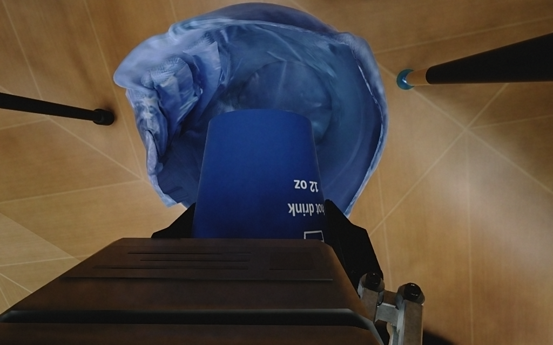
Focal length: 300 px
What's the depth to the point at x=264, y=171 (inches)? 5 in
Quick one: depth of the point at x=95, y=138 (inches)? 21 in
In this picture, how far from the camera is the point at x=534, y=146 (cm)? 47 cm
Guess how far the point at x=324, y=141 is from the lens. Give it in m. 0.47 m
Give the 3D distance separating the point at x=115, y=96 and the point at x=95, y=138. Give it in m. 0.09 m
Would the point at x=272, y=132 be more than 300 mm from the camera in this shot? no
